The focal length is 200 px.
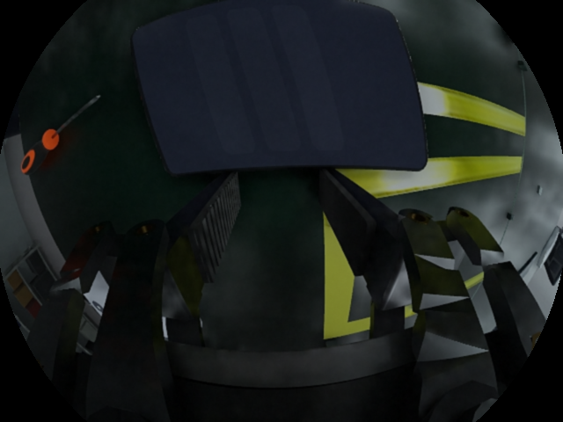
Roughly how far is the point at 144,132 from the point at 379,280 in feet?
0.45

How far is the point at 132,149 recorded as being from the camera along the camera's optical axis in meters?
0.10

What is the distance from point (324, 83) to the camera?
8.0 centimetres

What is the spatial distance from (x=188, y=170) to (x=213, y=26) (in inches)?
3.12

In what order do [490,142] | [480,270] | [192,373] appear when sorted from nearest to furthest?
[192,373] → [490,142] → [480,270]

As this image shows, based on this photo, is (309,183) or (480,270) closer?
(309,183)

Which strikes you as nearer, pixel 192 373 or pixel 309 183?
pixel 192 373

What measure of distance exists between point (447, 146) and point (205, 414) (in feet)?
0.55

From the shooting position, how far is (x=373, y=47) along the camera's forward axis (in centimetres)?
6.9

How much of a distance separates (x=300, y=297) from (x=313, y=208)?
0.08m

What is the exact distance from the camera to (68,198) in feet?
0.36

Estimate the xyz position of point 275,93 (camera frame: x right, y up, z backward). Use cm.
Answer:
(-0.3, 5.5, -8.2)

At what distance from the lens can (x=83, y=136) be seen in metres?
0.09

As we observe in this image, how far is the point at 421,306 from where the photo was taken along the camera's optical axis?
20 millimetres

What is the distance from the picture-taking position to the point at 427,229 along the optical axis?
3.4 cm

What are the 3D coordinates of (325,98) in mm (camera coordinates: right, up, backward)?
(21, 54, -83)

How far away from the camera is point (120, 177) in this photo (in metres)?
0.10
